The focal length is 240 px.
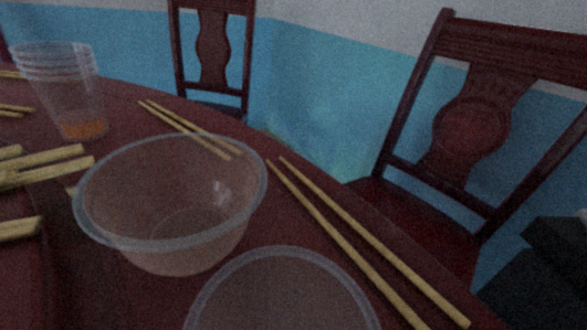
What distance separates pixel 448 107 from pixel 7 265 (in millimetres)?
866

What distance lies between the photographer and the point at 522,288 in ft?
0.819

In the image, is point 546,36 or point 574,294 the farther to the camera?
point 546,36

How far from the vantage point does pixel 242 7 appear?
1007mm

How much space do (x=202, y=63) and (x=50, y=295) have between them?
3.990 ft

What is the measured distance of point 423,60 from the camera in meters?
0.694

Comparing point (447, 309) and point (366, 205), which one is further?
point (366, 205)

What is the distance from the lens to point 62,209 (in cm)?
20.8

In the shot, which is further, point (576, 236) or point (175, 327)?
point (576, 236)

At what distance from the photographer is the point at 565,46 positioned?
0.524 metres

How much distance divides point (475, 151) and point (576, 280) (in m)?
0.556

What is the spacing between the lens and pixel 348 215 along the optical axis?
24.0 cm

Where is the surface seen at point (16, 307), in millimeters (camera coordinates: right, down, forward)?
(-138, 70, 119)

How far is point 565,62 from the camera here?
529 millimetres

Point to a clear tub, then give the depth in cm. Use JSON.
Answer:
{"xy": [166, 232], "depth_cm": 20.1}

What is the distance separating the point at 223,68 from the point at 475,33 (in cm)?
97.9

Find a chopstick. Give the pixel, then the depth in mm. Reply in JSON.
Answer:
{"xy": [460, 321], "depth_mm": 176}

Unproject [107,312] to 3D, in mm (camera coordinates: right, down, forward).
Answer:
(-117, 92, 153)

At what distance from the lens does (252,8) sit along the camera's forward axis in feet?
3.262
